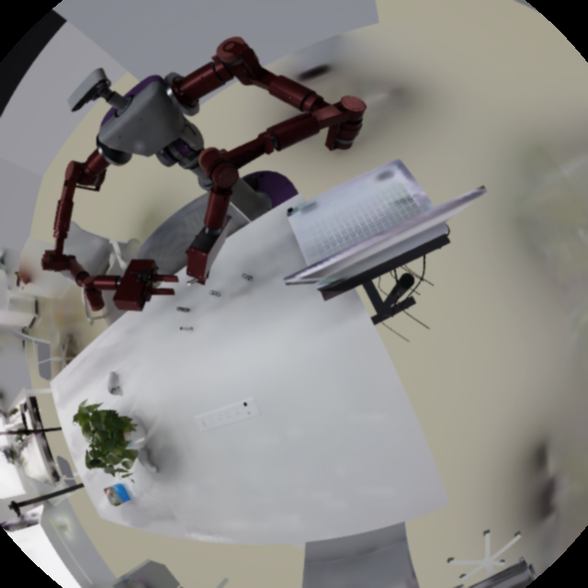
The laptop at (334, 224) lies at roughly 656 mm from the camera.
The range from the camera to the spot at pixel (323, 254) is 651 mm.
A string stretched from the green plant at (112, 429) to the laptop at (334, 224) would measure 1089 mm.
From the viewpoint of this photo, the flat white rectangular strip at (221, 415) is 842 mm away.
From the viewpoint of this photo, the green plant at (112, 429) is 736 mm away.
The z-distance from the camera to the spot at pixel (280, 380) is 797 mm.
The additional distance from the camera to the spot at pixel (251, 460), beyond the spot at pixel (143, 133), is 178 mm.
